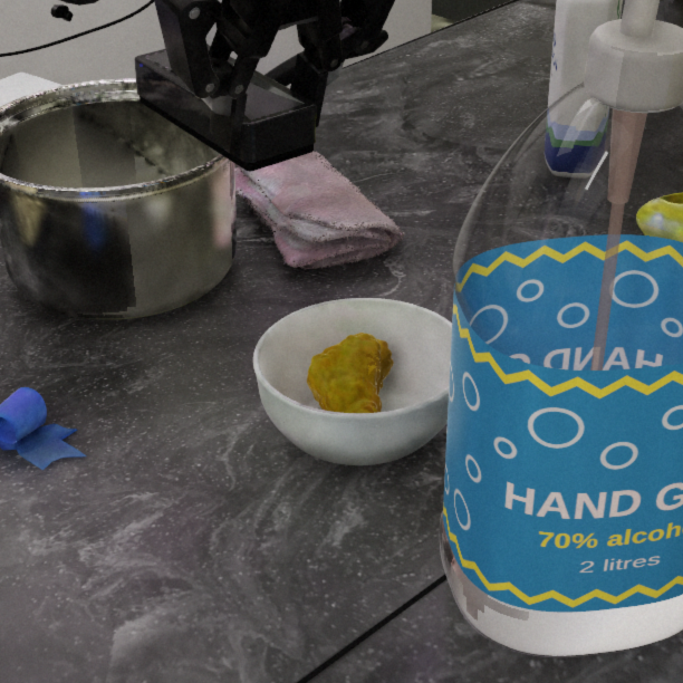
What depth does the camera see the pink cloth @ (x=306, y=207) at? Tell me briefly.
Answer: The camera is 88.3 cm from the pink cloth @ (x=306, y=207).
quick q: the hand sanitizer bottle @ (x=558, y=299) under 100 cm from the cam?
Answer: Yes
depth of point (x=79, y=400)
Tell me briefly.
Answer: The depth is 74.0 cm.
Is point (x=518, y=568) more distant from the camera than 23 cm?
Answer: Yes
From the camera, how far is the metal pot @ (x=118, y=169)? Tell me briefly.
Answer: It's about 91.6 cm away.
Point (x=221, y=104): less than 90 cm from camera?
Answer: Yes
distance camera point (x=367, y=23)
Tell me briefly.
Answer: It's about 68.1 cm away.
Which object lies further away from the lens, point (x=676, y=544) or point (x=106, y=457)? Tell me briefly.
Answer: Looks like point (x=106, y=457).
